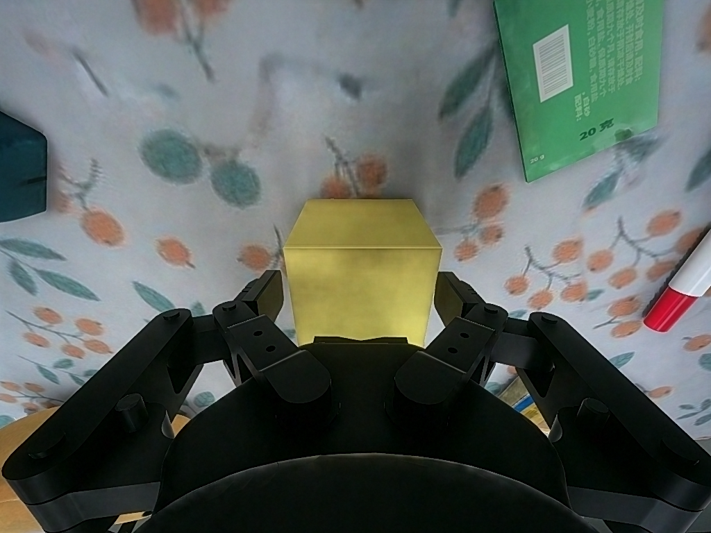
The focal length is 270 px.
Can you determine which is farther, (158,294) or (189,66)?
(158,294)

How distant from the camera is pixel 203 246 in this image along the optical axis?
0.639 feet

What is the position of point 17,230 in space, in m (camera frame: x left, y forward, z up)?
(0.239, 0.189, 0.025)

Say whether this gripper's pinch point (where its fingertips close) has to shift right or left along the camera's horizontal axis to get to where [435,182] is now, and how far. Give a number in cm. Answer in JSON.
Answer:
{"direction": "right", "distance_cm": 4.9}

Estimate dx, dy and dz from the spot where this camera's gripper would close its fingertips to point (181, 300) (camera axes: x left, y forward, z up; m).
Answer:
(0.147, 0.068, -0.020)

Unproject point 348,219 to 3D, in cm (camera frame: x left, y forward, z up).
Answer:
(0.4, 14.6, 2.6)

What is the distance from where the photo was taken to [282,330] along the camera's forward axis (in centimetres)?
24.0

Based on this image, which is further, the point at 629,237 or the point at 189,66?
the point at 629,237

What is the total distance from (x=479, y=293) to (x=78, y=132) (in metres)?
0.285

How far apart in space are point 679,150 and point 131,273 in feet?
1.242

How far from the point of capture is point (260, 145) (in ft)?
0.522

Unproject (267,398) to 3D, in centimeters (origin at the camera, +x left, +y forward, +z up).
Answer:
(2.1, 6.4, -3.2)

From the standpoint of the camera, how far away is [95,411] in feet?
0.198

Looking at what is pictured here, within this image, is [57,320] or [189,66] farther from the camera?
[57,320]

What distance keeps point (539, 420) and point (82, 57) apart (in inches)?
17.07

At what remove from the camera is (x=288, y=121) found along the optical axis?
15.2 centimetres

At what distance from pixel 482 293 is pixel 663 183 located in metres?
0.128

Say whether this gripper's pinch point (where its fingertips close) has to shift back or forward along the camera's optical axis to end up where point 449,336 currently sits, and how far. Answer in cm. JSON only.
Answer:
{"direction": "back", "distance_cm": 7.5}

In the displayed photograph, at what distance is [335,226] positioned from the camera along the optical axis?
0.138m

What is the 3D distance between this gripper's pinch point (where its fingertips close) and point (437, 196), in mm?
78

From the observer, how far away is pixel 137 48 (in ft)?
0.444

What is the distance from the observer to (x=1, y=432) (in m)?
0.246

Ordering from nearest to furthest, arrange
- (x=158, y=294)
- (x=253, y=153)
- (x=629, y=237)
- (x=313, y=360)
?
1. (x=313, y=360)
2. (x=253, y=153)
3. (x=629, y=237)
4. (x=158, y=294)

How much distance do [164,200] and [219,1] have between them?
0.115 metres

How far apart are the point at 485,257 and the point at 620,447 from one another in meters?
0.150

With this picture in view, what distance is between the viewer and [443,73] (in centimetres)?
14.0

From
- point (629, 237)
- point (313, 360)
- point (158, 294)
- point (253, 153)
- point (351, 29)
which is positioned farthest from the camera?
point (158, 294)
